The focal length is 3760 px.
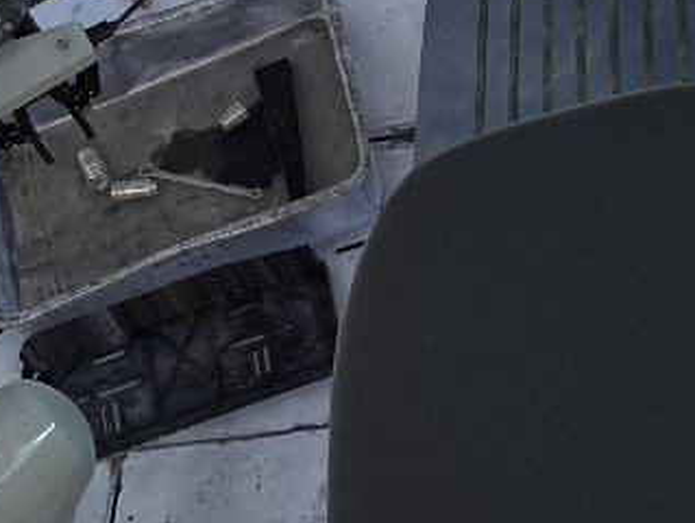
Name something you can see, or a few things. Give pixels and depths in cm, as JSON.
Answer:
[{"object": "flat black sheet", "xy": [245, 157], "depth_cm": 337.6}, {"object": "black rectangular tray", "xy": [197, 314], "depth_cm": 329.1}, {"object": "black tapered strip", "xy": [279, 101], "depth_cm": 338.3}]

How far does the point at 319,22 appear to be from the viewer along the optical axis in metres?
3.441

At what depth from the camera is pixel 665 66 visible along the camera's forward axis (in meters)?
2.725

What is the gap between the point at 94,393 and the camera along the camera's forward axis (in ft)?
10.766

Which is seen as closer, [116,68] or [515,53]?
[515,53]

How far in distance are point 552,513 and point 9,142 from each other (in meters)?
1.350

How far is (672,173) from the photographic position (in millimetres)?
2182

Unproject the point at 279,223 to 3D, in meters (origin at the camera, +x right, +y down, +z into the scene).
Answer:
(-0.059, -0.033, 3.262)

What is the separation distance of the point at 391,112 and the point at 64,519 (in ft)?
2.255

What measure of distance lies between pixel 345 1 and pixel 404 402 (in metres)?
1.337

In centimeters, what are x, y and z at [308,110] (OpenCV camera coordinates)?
(-3.5, -13.6, 338.5)

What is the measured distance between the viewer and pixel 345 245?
10.769 feet

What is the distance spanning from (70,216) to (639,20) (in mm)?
805

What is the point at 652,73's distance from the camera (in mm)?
2721

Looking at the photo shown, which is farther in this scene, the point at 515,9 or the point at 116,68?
the point at 116,68

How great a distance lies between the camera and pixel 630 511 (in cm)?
204.3

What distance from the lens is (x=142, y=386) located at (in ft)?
10.717
